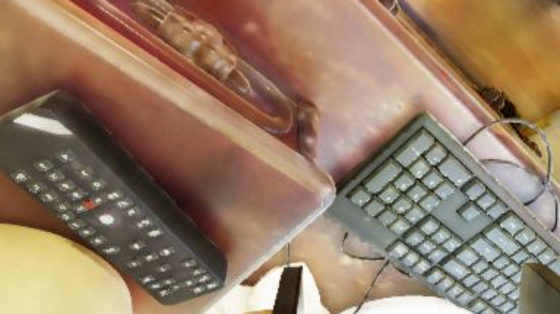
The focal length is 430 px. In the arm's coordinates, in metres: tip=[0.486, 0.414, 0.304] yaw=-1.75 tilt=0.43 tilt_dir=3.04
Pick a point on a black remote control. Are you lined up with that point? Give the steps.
Black remote control: at (170, 265)
Spot straight below the gripper: (349, 51)
Offset right in the image ≈ -0.130 m
Offset up in the image ≈ -0.084 m
Image right, in the arm's axes = (cos(yaw), sin(yaw)) = (cos(-1.75), sin(-1.75)) = (-0.178, -0.984)
Image up, in the arm's axes = (-sin(yaw), cos(yaw)) = (0.984, -0.178)
Move = offset right × image right + offset up × image up = -0.130 × (-0.178, -0.984) + (-0.084) × (0.984, -0.178) = (-0.060, 0.143) m
New position = tip + move = (0.486, 0.414) + (-0.060, 0.143) = (0.426, 0.557) m
Distance to move = √((-0.060)² + 0.143²) = 0.155 m
Lined up (within 0.02 m)? 0.155 ≥ 0.02, so no
